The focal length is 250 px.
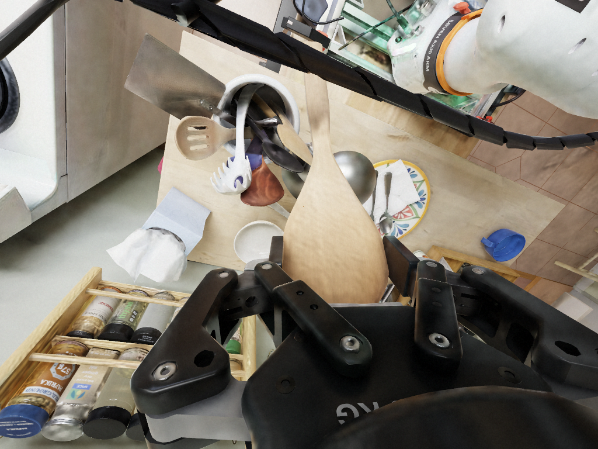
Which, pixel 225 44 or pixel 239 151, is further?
pixel 225 44

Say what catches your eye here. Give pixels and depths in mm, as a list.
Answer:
- metal turner [191,83]: 360 mm
- paprika jar [19,421]: 298 mm
- white napkin [400,183]: 695 mm
- wooden spice shelf [73,301]: 416 mm

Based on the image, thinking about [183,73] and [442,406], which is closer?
[442,406]

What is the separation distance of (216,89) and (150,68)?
0.287ft

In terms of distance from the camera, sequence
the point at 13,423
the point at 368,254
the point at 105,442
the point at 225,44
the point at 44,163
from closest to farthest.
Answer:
the point at 368,254 < the point at 13,423 < the point at 105,442 < the point at 44,163 < the point at 225,44

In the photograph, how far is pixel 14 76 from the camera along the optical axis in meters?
0.485

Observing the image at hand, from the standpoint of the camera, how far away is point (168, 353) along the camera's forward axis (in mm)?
71

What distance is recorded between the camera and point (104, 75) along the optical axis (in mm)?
652

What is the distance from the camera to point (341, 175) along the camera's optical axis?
7.53 inches

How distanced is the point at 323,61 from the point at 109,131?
0.887m

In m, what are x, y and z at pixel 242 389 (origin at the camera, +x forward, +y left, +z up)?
(0.070, 0.016, -0.046)

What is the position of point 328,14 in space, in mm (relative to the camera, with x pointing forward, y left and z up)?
(531, -62, 440)

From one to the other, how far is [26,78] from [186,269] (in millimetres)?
510

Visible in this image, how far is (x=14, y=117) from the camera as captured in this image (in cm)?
51.4

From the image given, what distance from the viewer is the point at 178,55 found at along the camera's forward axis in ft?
1.094

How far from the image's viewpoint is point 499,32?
0.262 metres

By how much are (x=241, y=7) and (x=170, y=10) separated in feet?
4.828

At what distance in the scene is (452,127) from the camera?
0.157 m
